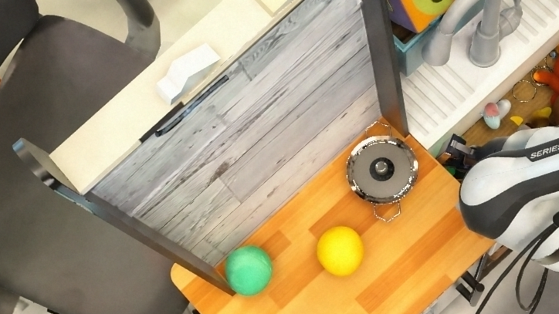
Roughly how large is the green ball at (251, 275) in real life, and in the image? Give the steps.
True size ~ 6.7 cm
Edges: (238, 249), (260, 292)
Apparent size = sqrt((260 - 238)**2 + (292 - 249)**2) = 48 px
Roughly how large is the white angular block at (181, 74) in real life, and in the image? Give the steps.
True size ~ 5.9 cm
Edges: (160, 95), (210, 47)
Apparent size = sqrt((210 - 160)**2 + (95 - 47)**2) = 69 px
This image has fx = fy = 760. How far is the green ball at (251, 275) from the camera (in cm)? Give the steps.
Distance = focal length * true size / apparent size = 760 * 6.7 / 48 = 106.1 cm
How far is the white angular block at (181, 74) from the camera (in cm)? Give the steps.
Distance = focal length * true size / apparent size = 760 * 5.9 / 69 = 65.0 cm
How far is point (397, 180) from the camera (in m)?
1.06
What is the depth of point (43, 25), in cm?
133.4
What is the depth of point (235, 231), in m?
1.05
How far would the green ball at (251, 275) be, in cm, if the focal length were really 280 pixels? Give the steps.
Distance = focal length * true size / apparent size = 280 * 6.7 / 48 = 39.1 cm
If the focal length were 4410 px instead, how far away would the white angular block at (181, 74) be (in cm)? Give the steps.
Distance = focal length * true size / apparent size = 4410 * 5.9 / 69 = 377.1 cm
